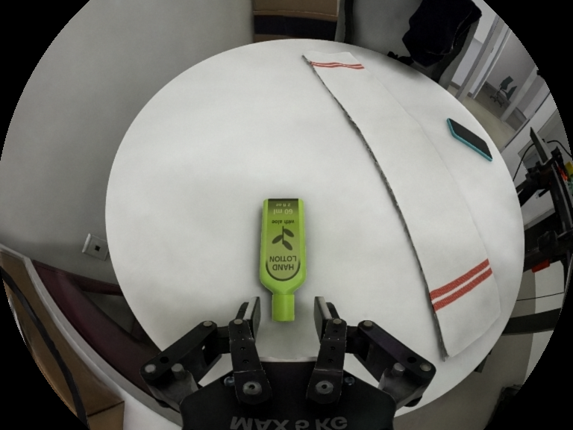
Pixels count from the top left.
How far across, left or right, is the white towel at (434,243) from the jaws? (Unit: meters)

right 0.181

How far across, left or right, is the green bottle at (277,253) from the jaws? (Unit: meters)

left 0.008

How far across, left or right, is the spot at (207,301) from the jaws? (Unit: meters)

left 0.079

How far across, left or right, is the spot at (460,145) from the jaws? (Unit: meters)

right 0.364

